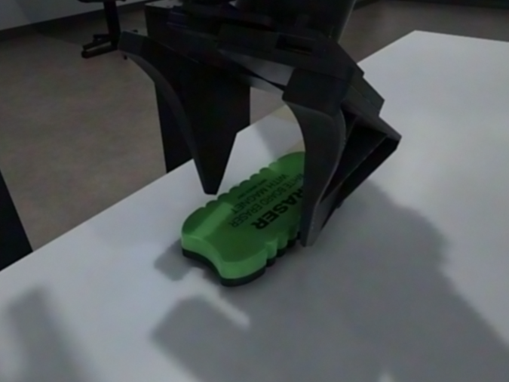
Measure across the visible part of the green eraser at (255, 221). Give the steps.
Actual size: about 5.7 cm
Edge pixels: (233, 186), (278, 257)
Size in the image = sqrt((278 - 233)^2 + (257 - 186)^2) = 84 px
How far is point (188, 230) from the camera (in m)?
0.230
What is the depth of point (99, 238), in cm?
25.5
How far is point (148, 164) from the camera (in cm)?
174.0
